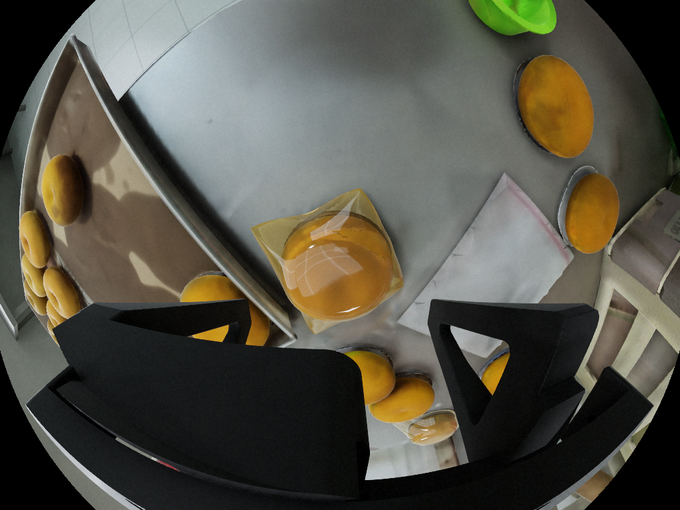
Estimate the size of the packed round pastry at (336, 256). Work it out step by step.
True span ≈ 8.0 cm
Opposite edges: (281, 284), (386, 232)
Apparent span = sqrt((386 - 281)^2 + (284 - 232)^2) = 117 px
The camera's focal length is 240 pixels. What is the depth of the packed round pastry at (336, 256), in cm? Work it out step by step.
Distance = focal length * true span / apparent span = 240 * 8.0 / 117 = 16.4 cm
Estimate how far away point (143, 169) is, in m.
0.125
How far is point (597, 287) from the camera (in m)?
0.216
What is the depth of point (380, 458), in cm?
42.9
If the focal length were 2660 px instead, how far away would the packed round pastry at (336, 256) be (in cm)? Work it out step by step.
Distance = focal length * true span / apparent span = 2660 * 8.0 / 117 = 181.9 cm
